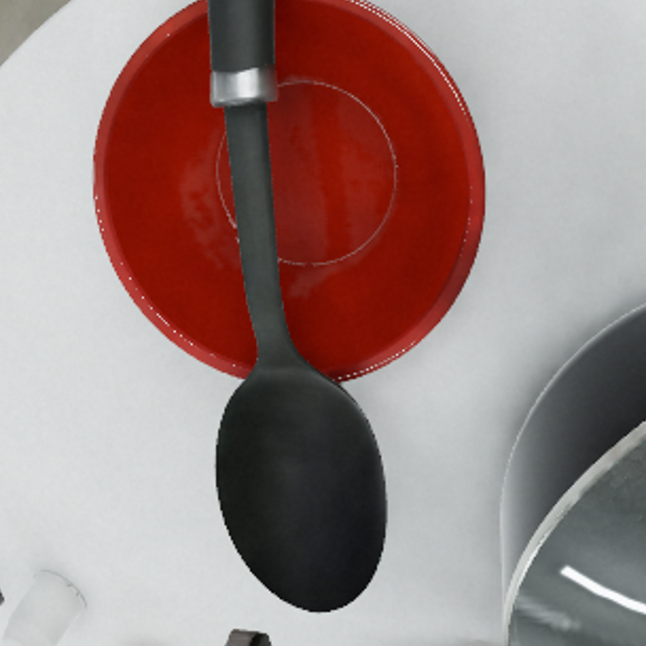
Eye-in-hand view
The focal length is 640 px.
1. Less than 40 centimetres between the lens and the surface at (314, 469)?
Yes
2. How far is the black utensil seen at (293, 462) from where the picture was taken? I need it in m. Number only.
0.281
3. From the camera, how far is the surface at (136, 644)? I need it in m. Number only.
0.456
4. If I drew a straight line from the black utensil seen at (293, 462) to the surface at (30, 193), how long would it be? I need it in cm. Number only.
20.2
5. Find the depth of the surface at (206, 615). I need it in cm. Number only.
42.2
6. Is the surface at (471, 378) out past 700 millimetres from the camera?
No
